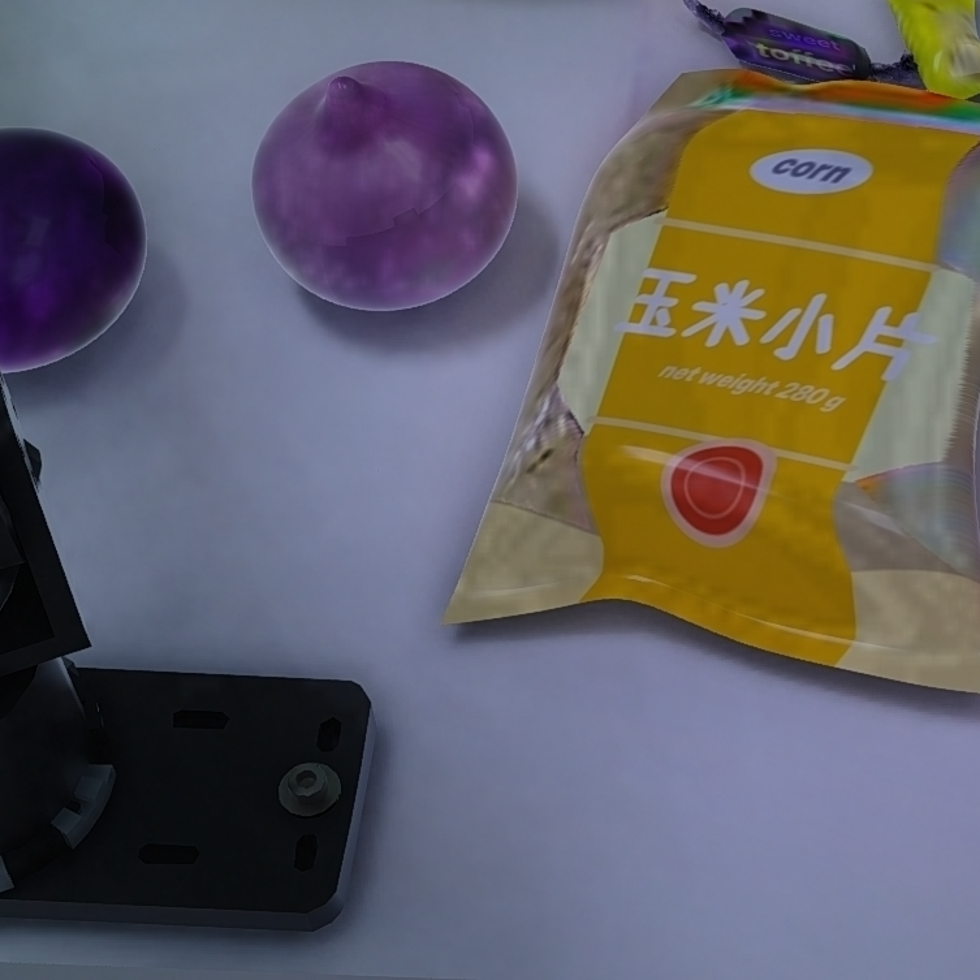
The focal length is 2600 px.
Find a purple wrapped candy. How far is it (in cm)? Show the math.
Position in the image: (786, 50)
Endpoints: (703, 23), (923, 83)
Size in the image = √((923 - 703)² + (83 - 23)²) = 228 px
Actual size ≈ 7.7 cm
Distance = focal length × actual size / size in the image = 2600 × 7.7 / 228 = 87.8 cm
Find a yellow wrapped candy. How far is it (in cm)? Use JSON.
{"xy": [942, 34], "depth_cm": 84.4}
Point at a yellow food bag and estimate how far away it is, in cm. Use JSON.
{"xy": [767, 484], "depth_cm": 70.0}
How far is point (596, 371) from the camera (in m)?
0.728
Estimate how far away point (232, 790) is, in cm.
67.4
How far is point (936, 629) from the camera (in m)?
0.694
